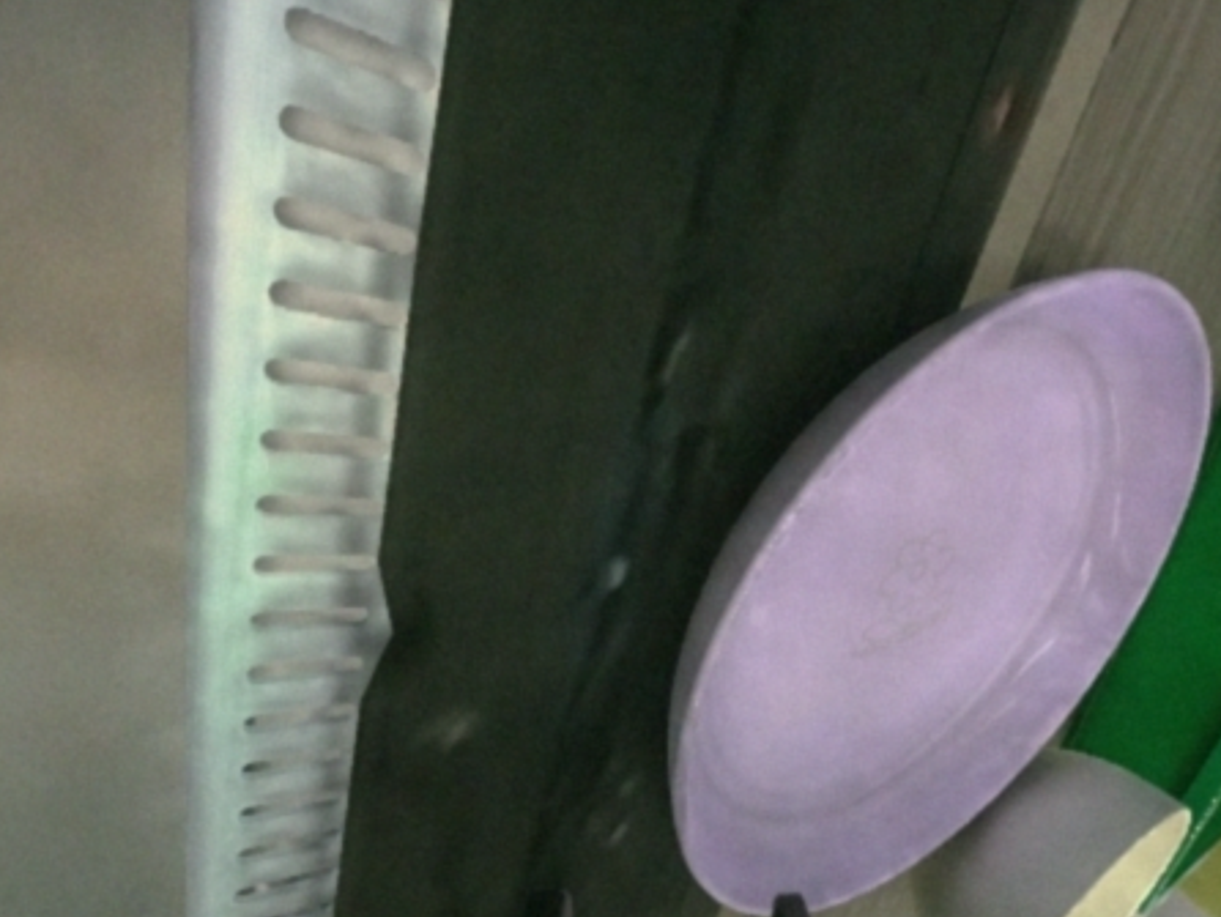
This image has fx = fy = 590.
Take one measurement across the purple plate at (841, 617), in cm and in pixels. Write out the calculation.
Real size ≈ 18.5 cm
Opposite edges: (701, 883), (1156, 276)
Size in the image = √((1156 − 701)² + (883 − 276)²) = 759 px
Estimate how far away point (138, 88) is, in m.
0.070
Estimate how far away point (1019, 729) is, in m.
0.230
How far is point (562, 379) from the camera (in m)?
0.106
